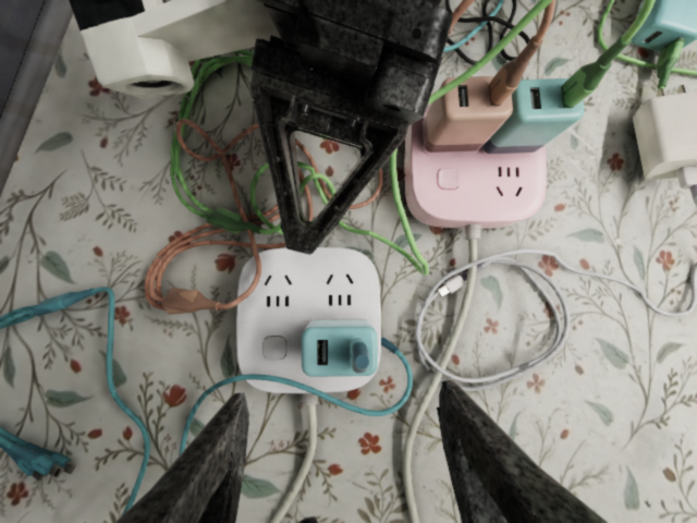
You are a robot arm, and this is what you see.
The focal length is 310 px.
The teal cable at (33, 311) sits 0.262 metres from the gripper's fingertips.
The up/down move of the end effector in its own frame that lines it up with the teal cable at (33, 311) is 0.056 metres down.
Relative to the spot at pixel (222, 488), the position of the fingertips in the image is higher.
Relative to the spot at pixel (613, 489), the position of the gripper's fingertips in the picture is higher.
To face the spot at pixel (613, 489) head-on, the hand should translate 0.205 metres right and 0.180 metres down.
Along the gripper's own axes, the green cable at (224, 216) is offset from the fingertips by 0.083 metres left, 0.002 metres up and 0.159 metres forward.
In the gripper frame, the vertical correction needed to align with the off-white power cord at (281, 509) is 0.178 metres down.
